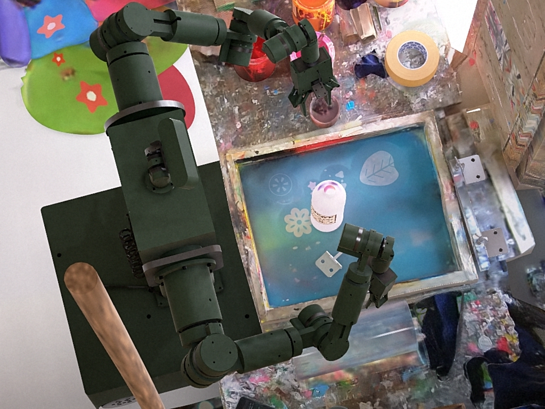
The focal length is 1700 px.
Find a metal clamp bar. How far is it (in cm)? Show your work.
Position in the image: (462, 202)
Edges: (452, 159), (485, 270)
Size in the image = sqrt((485 - 452)**2 + (270 - 159)**2) = 116 px
Actual size ~ 29.8 cm
Distance = focal length * actual size / size in the image = 1700 * 29.8 / 116 = 436.7 cm
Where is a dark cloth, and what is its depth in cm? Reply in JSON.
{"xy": [439, 325], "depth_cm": 424.1}
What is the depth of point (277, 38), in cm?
386.0
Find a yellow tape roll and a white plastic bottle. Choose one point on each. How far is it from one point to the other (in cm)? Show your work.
Yellow tape roll: pixel (423, 73), depth ~ 437.9 cm
White plastic bottle: pixel (322, 208), depth ~ 412.2 cm
Gap across the image ~ 44.1 cm
Depth gap = 437.9 - 412.2 = 25.7 cm
Total distance = sqrt(gap across the image**2 + depth gap**2) = sqrt(44.1**2 + 25.7**2) = 51.0 cm
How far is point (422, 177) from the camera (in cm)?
435.3
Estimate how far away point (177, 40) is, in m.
4.01
